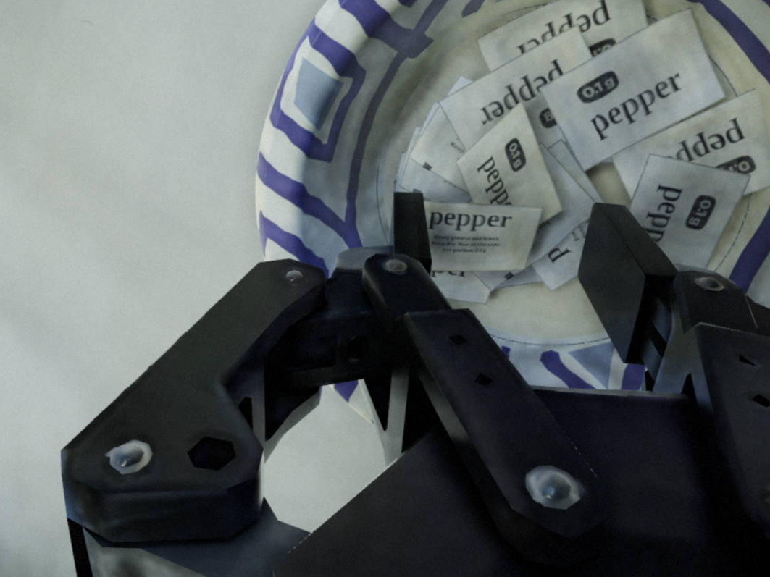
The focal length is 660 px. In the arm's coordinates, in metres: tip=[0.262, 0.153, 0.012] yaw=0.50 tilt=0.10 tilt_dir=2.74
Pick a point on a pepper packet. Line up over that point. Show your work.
Pepper packet: pixel (464, 245)
Spot straight below the gripper: (495, 221)
Error right in the image ≈ -0.007 m
Error up in the image ≈ -0.007 m
Image right, in the arm's axes = (cos(yaw), sin(yaw)) = (cos(0.50), sin(0.50)) = (0.878, 0.479)
Image up, in the arm's axes = (-sin(yaw), cos(yaw)) = (-0.479, 0.878)
Move = error right × image right + error up × image up = -0.007 × (0.878, 0.479) + (-0.007) × (-0.479, 0.878) = (-0.003, -0.009) m
Target = tip + move = (0.262, 0.153) + (-0.003, -0.009) = (0.259, 0.144) m
Distance to move = √((-0.003)² + (-0.009)²) = 0.009 m
Already lined up (within 0.02 m)? 0.009 < 0.02, so yes
